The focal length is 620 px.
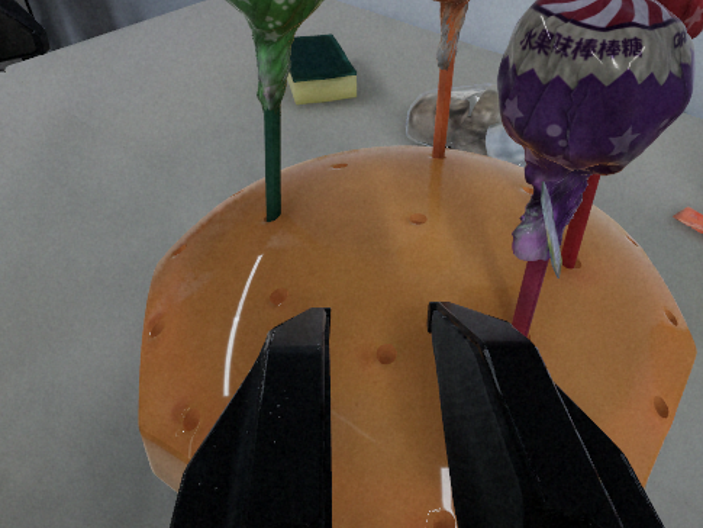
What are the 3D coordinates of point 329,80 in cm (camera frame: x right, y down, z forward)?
(-2.2, -18.9, 64.3)

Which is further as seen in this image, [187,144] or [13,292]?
[187,144]

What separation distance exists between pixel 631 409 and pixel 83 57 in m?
0.78

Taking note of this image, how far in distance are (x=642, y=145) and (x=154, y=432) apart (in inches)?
4.55

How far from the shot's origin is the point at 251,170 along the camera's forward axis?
571 millimetres

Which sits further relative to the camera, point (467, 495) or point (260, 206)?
point (260, 206)

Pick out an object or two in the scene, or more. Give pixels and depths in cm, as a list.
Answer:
- purple lollipop (618, 42): 7.7 cm

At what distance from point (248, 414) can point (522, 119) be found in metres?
0.06

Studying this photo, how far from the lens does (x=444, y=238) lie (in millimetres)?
146

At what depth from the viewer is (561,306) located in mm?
138

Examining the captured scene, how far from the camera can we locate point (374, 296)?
13.6cm

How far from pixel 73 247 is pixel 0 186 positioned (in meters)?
0.12

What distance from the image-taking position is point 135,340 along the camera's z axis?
42.7 cm

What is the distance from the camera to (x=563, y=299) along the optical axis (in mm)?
139

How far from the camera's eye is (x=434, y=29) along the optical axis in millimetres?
785

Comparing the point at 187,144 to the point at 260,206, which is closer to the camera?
the point at 260,206

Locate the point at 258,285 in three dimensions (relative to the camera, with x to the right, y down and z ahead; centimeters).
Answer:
(-2.2, 0.5, 14.6)

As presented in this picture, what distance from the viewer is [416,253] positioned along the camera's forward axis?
0.469 ft
